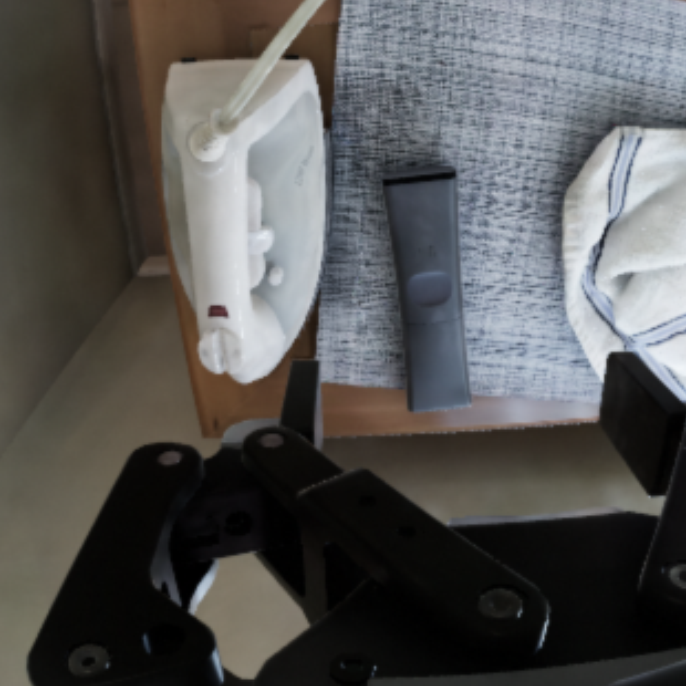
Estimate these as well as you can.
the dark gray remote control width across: 48 mm
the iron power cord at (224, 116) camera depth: 280 mm
